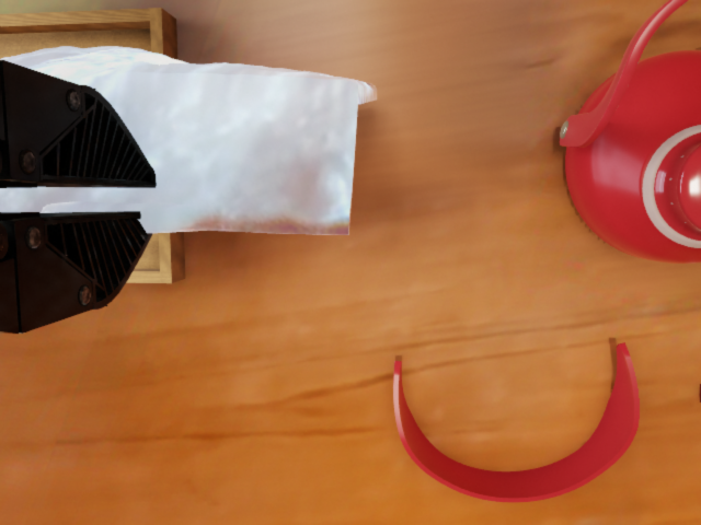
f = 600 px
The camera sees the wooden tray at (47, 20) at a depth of 39.8 centimeters.
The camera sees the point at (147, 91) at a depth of 18.9 centimeters.
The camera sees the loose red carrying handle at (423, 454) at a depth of 40.8 centimeters.
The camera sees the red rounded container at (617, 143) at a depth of 34.2 centimeters.
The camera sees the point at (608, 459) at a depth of 38.6 centimeters.
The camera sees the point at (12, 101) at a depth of 12.3 centimeters.
